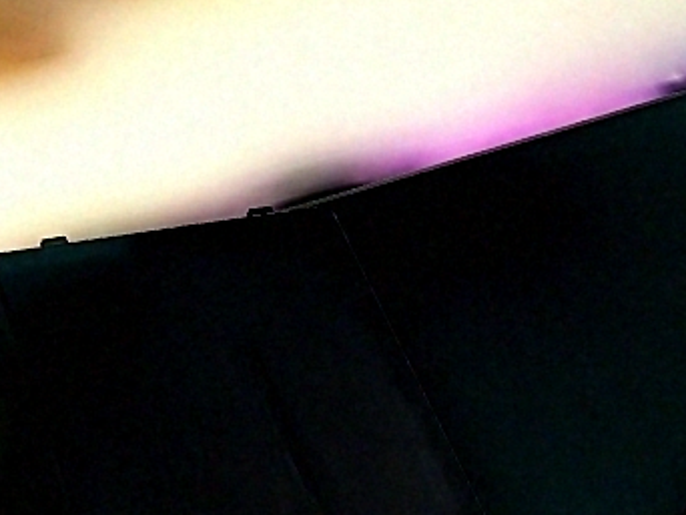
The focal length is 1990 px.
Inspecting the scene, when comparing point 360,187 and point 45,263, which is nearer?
point 45,263

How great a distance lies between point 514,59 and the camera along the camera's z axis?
34.2 centimetres

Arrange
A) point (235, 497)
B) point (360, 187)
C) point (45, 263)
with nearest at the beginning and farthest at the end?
point (235, 497)
point (45, 263)
point (360, 187)

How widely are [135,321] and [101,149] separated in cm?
4.7

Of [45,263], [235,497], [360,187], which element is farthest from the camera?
[360,187]

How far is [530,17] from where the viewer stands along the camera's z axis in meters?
0.35

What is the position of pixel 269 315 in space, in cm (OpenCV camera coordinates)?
(-1.1, 0.9, 29.2)

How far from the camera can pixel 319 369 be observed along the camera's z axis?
0.29 metres

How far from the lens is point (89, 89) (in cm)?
33.2

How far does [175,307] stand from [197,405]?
0.02 m

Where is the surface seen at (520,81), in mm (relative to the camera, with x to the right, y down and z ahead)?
(30, -30, 339)

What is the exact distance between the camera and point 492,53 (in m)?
0.34

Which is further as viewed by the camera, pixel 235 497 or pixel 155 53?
pixel 155 53

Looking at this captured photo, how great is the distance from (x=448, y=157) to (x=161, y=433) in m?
0.08

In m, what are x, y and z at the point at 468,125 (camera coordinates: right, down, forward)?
(0.021, -0.022, 0.332)

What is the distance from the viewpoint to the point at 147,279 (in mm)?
292

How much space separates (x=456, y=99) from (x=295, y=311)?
6.0cm

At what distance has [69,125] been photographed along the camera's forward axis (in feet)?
1.07

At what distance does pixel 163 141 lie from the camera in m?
0.33

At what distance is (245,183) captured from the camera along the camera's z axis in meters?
0.32

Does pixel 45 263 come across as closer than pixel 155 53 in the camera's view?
Yes

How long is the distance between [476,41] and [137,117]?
6.1 cm

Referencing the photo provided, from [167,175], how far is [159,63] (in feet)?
0.08
